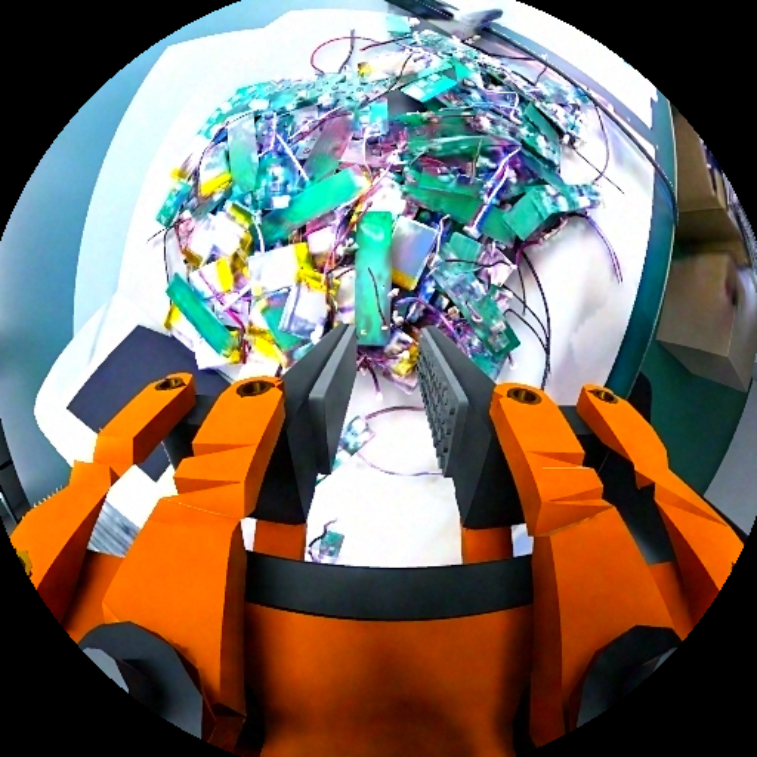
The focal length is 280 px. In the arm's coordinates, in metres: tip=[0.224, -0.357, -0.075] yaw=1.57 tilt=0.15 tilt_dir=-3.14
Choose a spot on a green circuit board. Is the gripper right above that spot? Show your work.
Green circuit board: at (373, 256)
Going straight down, the gripper lands at: (386, 343)
Error right in the picture ≈ -0.008 m
Error up in the picture ≈ 0.043 m
Picture right, in the arm's axes = (cos(yaw), sin(yaw)) = (cos(1.57), sin(1.57)) = (0.001, 1.000)
Picture up, in the arm's axes = (-sin(yaw), cos(yaw)) = (-1.000, 0.001)
Move = error right * picture right + error up * picture up = -0.008 * (0.001, 1.000) + 0.043 * (-1.000, 0.001) = (-0.043, -0.008) m
New position = tip + move = (0.224, -0.357) + (-0.043, -0.008) = (0.181, -0.365) m
Distance to move = sqrt((-0.043)^2 + (-0.008)^2) = 0.044 m
Lined up (within 0.02 m)? 0.044 >= 0.02, so no
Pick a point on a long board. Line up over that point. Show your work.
Long board: at (188, 302)
Going straight down, the gripper lands at: (386, 343)
Error right in the picture ≈ -0.121 m
Error up in the picture ≈ 0.025 m
Picture right, in the arm's axes = (cos(yaw), sin(yaw)) = (cos(1.57), sin(1.57)) = (0.001, 1.000)
Picture up, in the arm's axes = (-sin(yaw), cos(yaw)) = (-1.000, 0.001)
Move = error right * picture right + error up * picture up = -0.121 * (0.001, 1.000) + 0.025 * (-1.000, 0.001) = (-0.025, -0.121) m
New position = tip + move = (0.224, -0.357) + (-0.025, -0.121) = (0.199, -0.478) m
Distance to move = sqrt((-0.025)^2 + (-0.121)^2) = 0.124 m
Already lined up (within 0.02 m)? 0.124 >= 0.02, so no
